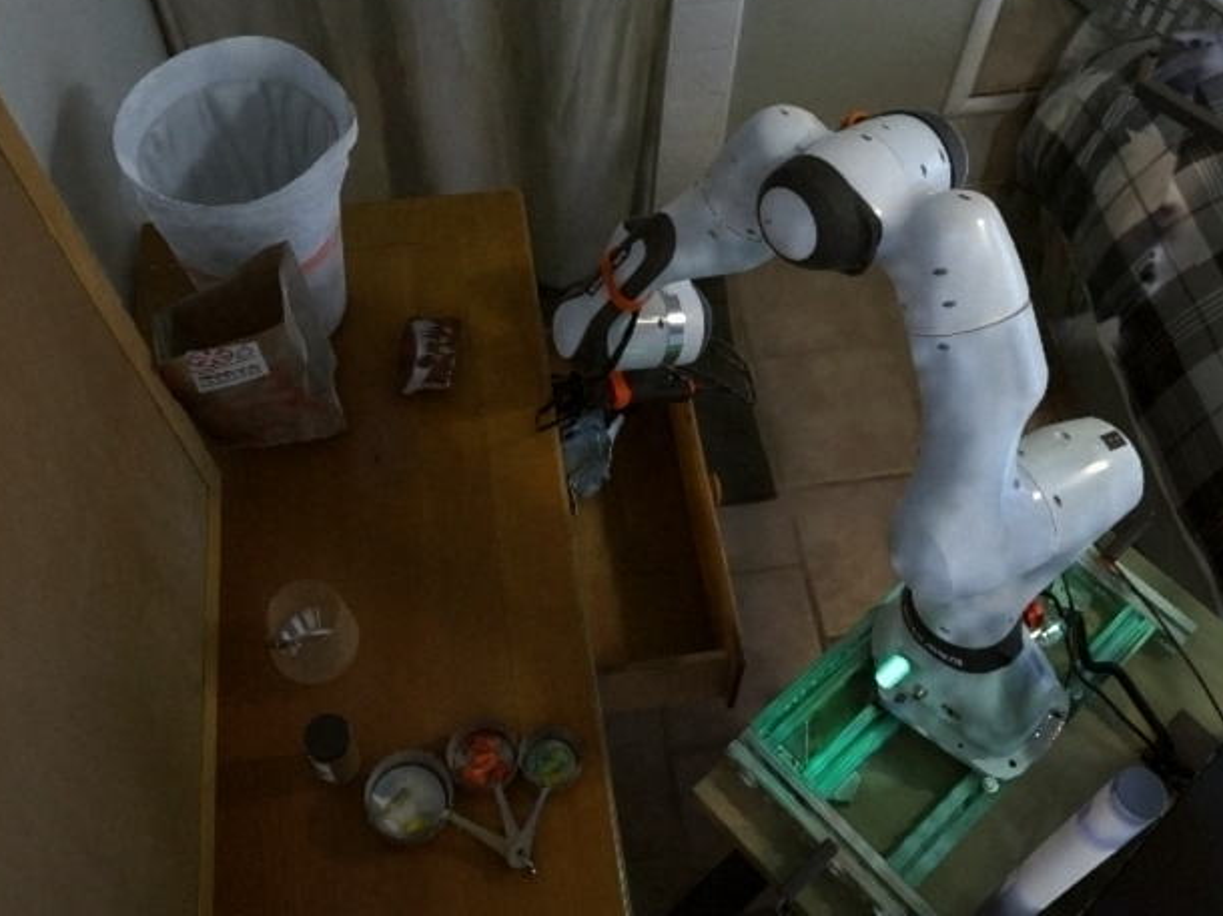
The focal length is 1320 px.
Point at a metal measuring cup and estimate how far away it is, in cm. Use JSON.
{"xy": [420, 764], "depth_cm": 132.1}
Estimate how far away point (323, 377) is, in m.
1.48
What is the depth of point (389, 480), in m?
1.51
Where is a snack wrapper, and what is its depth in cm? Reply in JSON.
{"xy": [424, 343], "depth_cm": 157.9}
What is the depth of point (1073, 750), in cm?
147.3
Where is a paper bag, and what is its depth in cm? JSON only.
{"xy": [225, 355], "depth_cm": 130.7}
